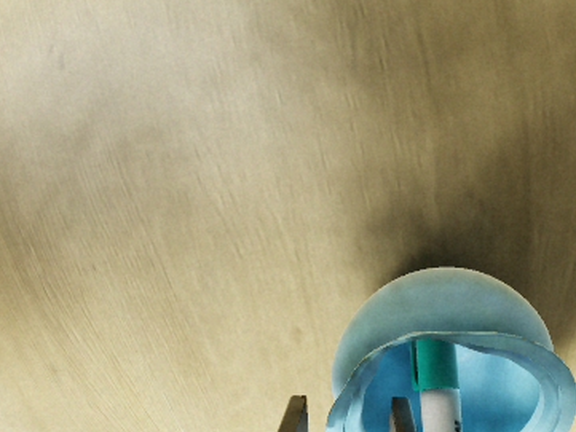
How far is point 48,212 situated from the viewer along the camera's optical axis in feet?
0.794

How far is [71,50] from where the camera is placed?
205 millimetres

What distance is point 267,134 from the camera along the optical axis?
20.8 centimetres

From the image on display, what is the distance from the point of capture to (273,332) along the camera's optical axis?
250mm

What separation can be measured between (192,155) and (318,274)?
0.083 meters

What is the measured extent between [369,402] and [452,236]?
0.093 metres

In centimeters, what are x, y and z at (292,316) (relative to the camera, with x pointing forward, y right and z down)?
(24.4, 0.2, 5.2)

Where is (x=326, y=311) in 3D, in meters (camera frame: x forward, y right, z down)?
(0.240, 0.019, 0.048)

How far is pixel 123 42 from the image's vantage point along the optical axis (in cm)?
20.0

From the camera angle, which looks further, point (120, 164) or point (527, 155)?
point (120, 164)

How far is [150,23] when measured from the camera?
19.5cm

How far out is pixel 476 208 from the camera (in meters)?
0.206

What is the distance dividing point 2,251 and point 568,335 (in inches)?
13.09

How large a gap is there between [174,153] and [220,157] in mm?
23

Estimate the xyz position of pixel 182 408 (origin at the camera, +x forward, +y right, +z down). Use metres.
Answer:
(0.286, -0.070, 0.121)

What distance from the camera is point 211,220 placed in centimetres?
22.9

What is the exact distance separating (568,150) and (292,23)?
13.4cm

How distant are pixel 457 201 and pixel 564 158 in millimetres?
54

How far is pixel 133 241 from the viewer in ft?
0.788
